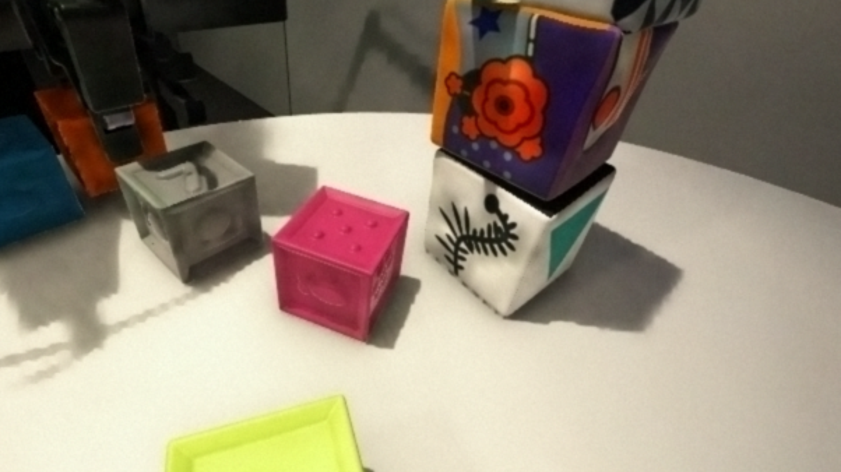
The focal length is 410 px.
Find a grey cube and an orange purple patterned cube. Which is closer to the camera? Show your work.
Grey cube: pixel (175, 210), depth: about 20.6 cm
Orange purple patterned cube: pixel (539, 91), depth: about 16.9 cm
Compare the depths: 16.9 < 20.6
Closer: orange purple patterned cube
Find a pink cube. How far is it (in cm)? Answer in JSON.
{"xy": [324, 252], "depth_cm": 19.3}
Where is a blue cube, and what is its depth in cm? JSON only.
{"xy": [23, 192], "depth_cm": 23.9}
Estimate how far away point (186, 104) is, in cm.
38.9
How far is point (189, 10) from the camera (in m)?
0.440
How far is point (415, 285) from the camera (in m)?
0.252
